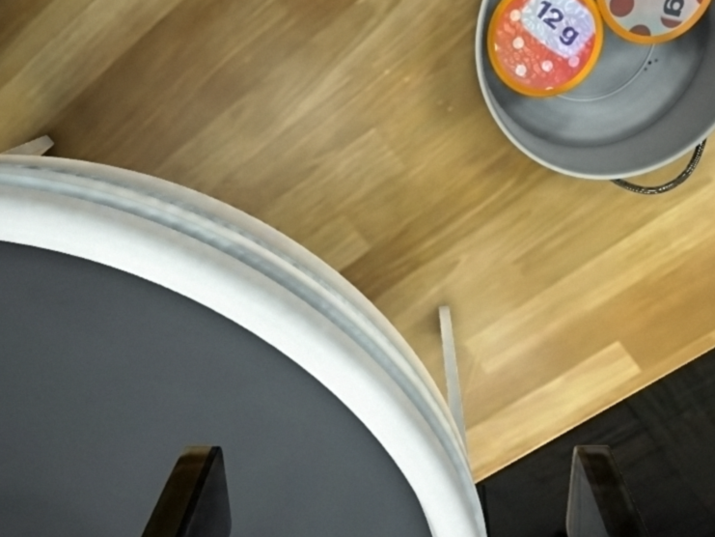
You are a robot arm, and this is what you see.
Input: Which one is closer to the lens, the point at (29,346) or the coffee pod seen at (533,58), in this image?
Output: the point at (29,346)
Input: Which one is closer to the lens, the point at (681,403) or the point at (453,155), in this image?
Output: the point at (453,155)
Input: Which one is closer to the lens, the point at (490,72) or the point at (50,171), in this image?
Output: the point at (50,171)
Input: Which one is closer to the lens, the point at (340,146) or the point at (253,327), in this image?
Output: the point at (253,327)
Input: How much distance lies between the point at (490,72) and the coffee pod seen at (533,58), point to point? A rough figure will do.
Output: 2 inches
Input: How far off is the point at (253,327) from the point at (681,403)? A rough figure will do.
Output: 50 inches
